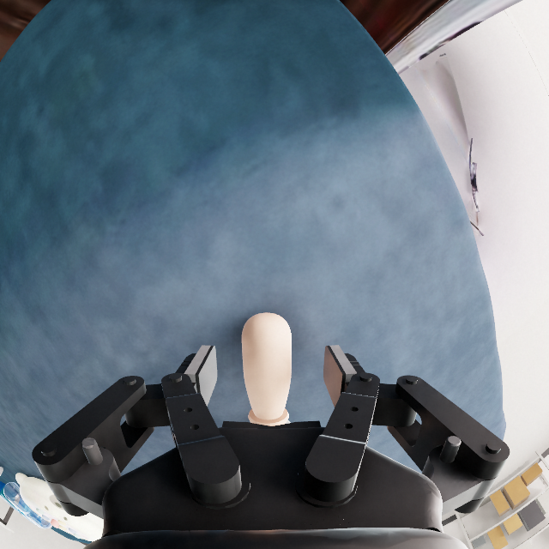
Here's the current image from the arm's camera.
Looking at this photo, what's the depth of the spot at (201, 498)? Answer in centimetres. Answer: 4.5 centimetres
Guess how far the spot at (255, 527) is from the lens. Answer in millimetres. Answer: 40 millimetres
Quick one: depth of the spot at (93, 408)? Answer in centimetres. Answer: 7.3 centimetres
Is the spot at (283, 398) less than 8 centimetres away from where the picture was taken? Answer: no
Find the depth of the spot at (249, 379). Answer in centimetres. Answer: 14.6 centimetres
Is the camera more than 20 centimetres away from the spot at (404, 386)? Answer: no
